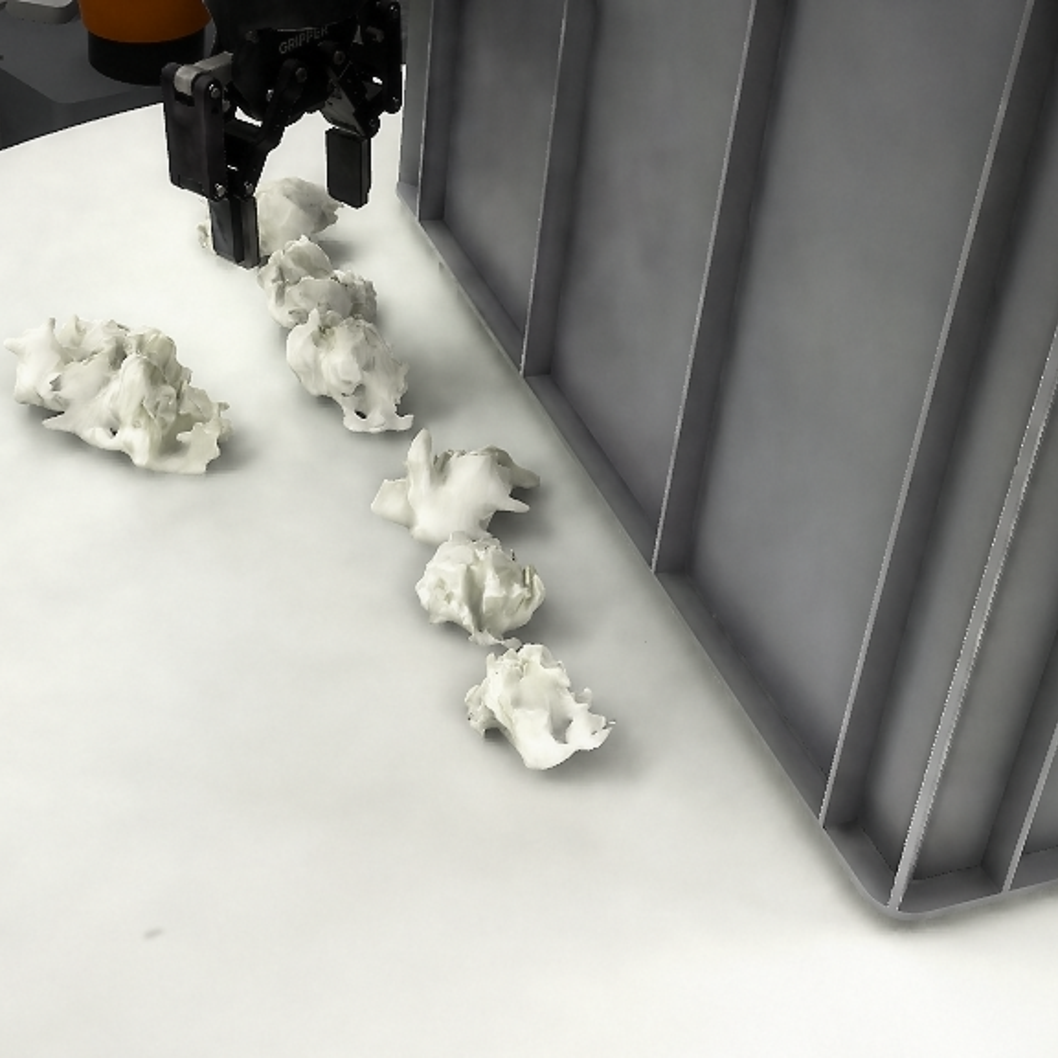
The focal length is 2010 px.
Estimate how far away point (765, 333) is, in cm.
78.6
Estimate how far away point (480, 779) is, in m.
0.773
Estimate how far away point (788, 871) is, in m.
0.761
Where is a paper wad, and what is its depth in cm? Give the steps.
Position in the image: (157, 390)
Edge pixels: (9, 338), (231, 433)
Span in the image = sqrt((231 - 9)^2 + (433 - 338)^2) = 241 px
Actual span: about 10.5 cm
Depth = focal length * actual span / span in the image = 2010 * 10.5 / 241 = 87.6 cm
